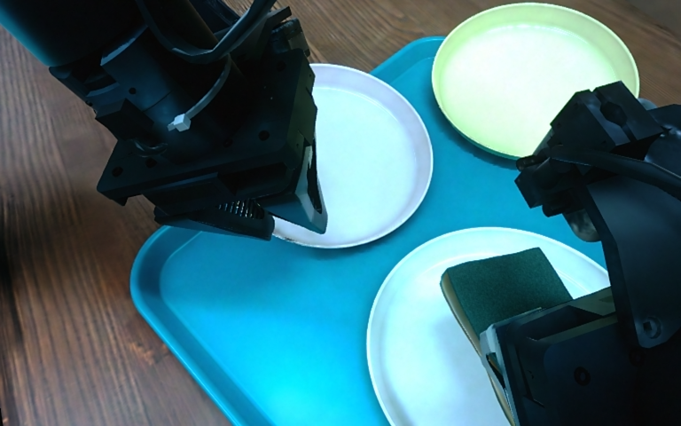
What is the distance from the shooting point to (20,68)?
47.1 centimetres

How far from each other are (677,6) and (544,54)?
209 mm

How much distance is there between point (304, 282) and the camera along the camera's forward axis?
33.7 cm

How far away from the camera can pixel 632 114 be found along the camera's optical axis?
0.378 feet

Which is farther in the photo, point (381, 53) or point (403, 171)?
point (381, 53)

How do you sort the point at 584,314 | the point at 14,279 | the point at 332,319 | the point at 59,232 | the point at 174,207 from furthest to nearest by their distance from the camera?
the point at 59,232 → the point at 14,279 → the point at 332,319 → the point at 174,207 → the point at 584,314

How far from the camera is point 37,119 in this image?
0.432 m

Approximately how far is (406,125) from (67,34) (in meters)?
0.306

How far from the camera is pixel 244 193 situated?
19.0cm

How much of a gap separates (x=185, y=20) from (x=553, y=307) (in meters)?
0.167

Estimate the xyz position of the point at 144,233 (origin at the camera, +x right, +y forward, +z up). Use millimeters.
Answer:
(-165, 363, -17)

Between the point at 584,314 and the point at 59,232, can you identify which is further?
the point at 59,232

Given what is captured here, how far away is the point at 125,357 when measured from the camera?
12.21 inches

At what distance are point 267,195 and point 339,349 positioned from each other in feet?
0.531

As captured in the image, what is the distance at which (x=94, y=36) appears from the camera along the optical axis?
13.9cm

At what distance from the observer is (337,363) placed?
0.305 metres

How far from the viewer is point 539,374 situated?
0.127 m

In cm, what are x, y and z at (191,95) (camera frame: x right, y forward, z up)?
(-5.7, 16.4, 4.5)

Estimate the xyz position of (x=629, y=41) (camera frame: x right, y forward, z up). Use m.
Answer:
(0.331, 0.497, 0.197)

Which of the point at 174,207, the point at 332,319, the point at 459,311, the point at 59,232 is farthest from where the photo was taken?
the point at 59,232

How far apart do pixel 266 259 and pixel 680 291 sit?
27.3 centimetres

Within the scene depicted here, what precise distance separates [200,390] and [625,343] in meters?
0.262

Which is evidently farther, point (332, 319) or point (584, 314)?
point (332, 319)
